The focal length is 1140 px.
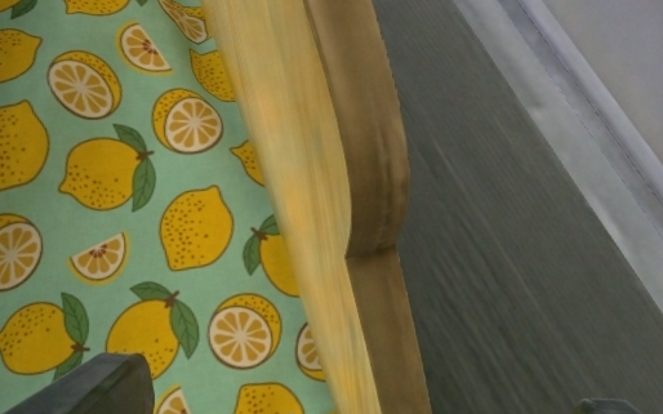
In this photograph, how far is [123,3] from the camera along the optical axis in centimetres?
34.3

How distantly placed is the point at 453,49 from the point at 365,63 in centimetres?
35.5

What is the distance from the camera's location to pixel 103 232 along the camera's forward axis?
31.2cm

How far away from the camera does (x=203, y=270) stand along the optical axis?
31.4cm

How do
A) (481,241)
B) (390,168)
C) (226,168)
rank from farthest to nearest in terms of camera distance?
(481,241)
(226,168)
(390,168)

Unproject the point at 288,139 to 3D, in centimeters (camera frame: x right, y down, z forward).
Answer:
(-0.9, -1.4, 23.1)

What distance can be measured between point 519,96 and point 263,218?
21.4cm

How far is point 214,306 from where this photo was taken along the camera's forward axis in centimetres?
31.2

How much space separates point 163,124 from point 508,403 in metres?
0.161

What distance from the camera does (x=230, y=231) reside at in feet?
1.046

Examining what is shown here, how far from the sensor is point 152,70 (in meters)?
0.332

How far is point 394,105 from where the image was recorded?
163 mm

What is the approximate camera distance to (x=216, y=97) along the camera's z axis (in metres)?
0.341

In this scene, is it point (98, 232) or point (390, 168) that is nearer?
point (390, 168)

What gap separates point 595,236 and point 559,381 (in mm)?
66

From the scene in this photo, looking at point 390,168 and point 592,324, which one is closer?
point 390,168

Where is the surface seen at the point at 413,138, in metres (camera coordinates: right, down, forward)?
(0.034, -0.029, 0.478)

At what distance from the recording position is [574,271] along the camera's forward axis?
1.410ft

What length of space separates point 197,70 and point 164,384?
9.8cm

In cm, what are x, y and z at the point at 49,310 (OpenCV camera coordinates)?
(-7.5, 2.7, 30.3)

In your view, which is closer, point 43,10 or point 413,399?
point 413,399

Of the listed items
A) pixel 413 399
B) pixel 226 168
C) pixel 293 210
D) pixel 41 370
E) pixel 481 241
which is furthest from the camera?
pixel 481 241

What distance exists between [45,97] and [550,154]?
0.228 meters
